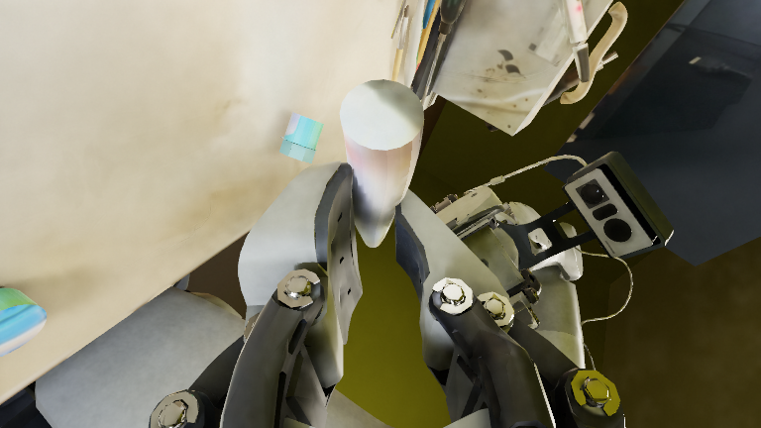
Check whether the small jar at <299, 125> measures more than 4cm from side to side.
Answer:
nope
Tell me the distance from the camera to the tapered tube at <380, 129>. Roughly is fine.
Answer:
8cm
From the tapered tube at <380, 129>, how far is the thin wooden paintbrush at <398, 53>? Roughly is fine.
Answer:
36cm
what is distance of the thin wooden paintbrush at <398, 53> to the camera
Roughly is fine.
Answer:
41cm
